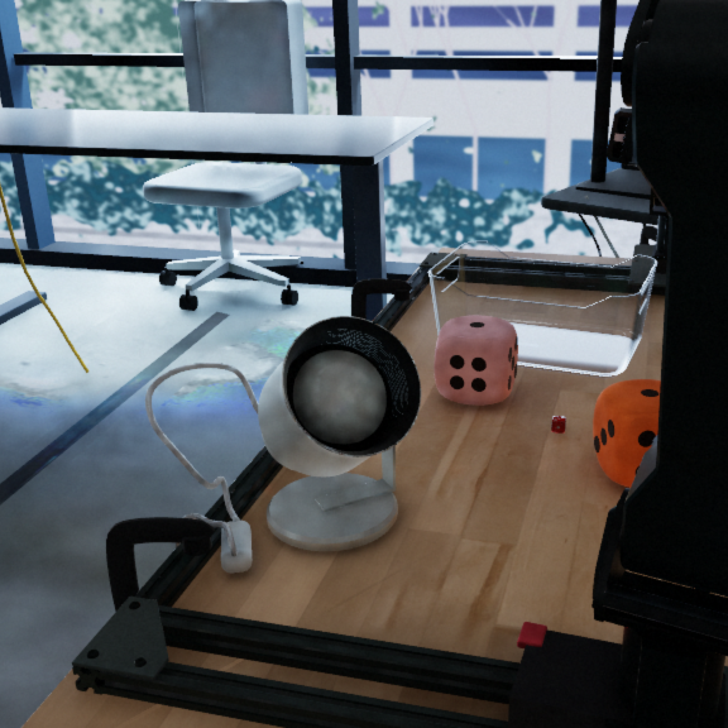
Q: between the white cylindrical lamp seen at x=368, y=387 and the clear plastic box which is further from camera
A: The clear plastic box.
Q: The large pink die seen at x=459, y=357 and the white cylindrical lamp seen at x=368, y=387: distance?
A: 279 mm.
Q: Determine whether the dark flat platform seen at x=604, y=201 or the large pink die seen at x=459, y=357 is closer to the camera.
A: The large pink die.
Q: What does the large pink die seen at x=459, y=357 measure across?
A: 94 mm.
